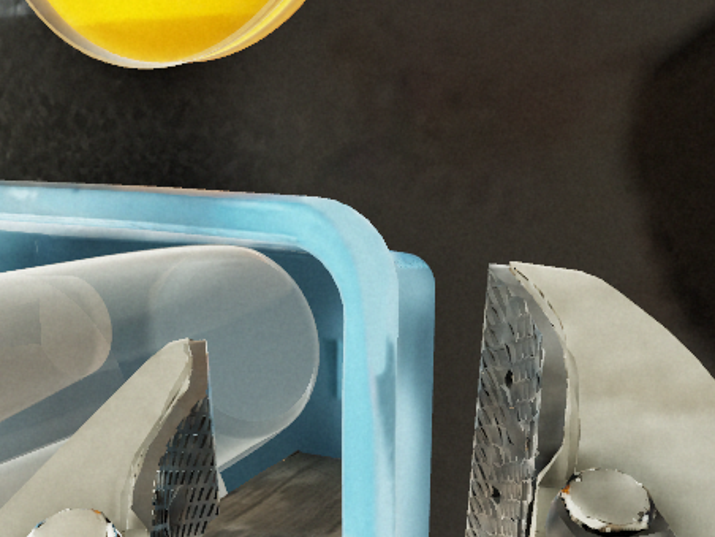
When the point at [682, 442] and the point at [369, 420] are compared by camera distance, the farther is the point at [369, 420].
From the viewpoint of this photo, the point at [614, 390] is 9 centimeters away.
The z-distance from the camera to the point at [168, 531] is 11 centimeters.
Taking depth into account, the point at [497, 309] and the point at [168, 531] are 5 centimeters apart.
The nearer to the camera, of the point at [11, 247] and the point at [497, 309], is the point at [497, 309].
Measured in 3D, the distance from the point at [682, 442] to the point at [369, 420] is 7 centimeters.
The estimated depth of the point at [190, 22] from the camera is 23 centimeters.
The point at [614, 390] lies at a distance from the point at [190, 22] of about 17 centimeters.
